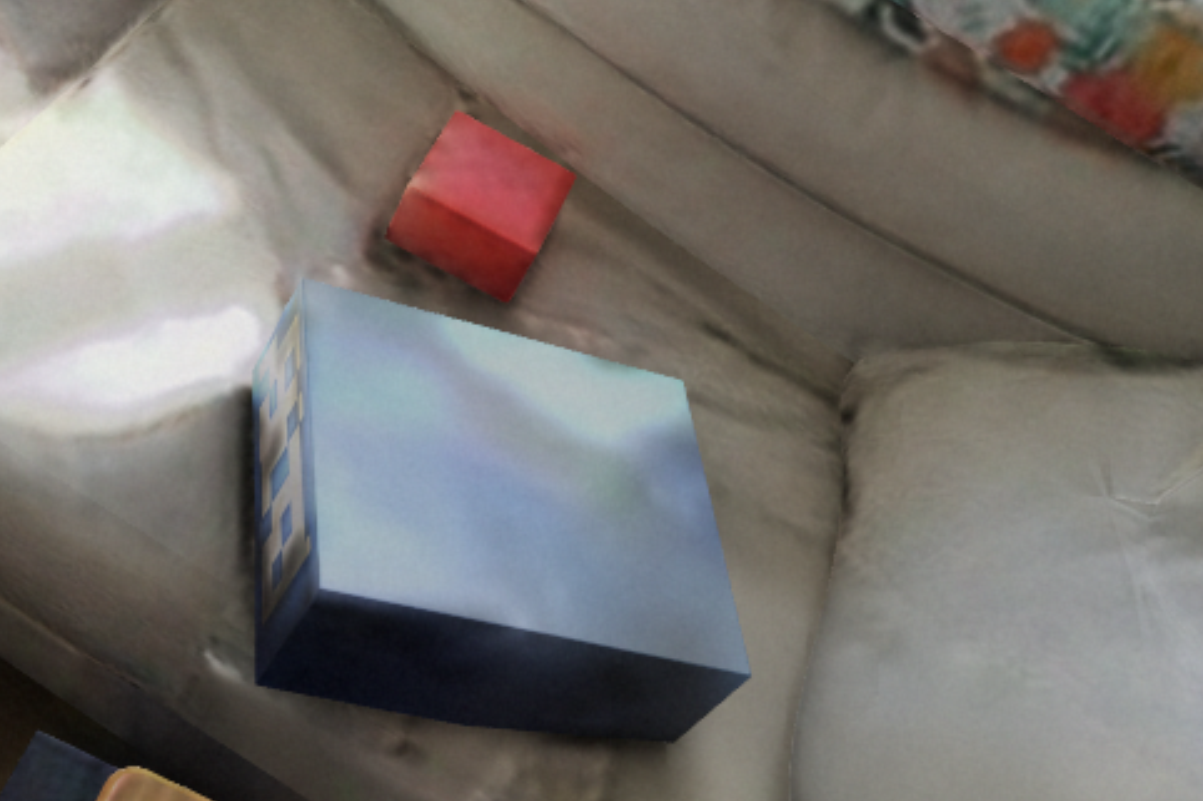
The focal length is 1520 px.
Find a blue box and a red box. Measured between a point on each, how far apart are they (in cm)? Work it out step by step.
Blue box: pixel (413, 525), depth ≈ 95.9 cm
Red box: pixel (487, 178), depth ≈ 122.9 cm
Difference in the image plane ≈ 26.9 cm
Depth difference = 122.9 − 95.9 = 27.0 cm
Total distance = √(difference in the image plane² + depth difference²) = √(26.9² + 27.0²) = 38.1 cm
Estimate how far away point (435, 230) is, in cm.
121.6
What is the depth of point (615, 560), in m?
1.012
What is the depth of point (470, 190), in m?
1.214
